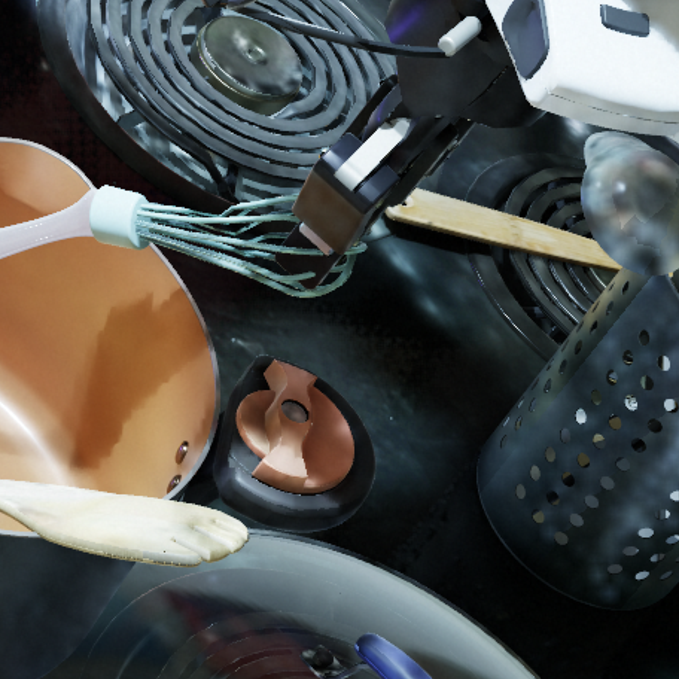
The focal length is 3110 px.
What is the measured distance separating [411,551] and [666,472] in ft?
0.429

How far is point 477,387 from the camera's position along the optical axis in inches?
63.40

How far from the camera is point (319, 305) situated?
1.595 meters

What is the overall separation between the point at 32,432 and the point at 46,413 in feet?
0.036

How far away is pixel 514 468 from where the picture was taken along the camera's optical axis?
1527 millimetres

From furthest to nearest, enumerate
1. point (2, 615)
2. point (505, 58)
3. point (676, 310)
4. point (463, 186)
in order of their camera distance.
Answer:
point (463, 186), point (676, 310), point (2, 615), point (505, 58)

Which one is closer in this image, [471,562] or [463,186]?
[471,562]

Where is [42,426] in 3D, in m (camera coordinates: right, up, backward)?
(-0.135, -0.040, -1.411)

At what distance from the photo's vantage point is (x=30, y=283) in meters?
1.386

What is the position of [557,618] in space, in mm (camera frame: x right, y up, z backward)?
(107, -137, -1524)

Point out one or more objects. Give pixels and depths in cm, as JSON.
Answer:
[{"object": "wooden spoon", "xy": [441, 213], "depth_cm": 166.5}, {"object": "wooden slotted utensil", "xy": [51, 507], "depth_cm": 120.9}, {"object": "steel ladle", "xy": [636, 192], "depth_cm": 140.2}]

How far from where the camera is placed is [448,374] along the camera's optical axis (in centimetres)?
160.7

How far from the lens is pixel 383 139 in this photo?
117.7cm

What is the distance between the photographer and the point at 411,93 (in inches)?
46.04

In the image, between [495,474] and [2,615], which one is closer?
[2,615]

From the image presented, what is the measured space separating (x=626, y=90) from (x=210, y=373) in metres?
0.281

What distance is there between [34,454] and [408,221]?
0.323m

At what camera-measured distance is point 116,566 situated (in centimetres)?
126.0
